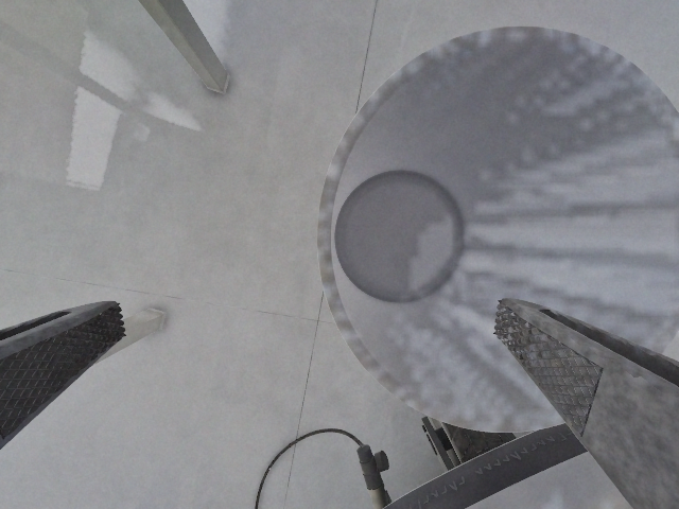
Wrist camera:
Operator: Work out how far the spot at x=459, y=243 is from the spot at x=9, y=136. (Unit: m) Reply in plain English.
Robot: It's about 0.621 m.
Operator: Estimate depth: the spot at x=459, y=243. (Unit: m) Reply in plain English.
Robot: Maybe 0.399 m.
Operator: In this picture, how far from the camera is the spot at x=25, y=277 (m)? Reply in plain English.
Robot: About 0.371 m.
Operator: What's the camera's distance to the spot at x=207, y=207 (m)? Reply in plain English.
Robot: Its depth is about 0.379 m.
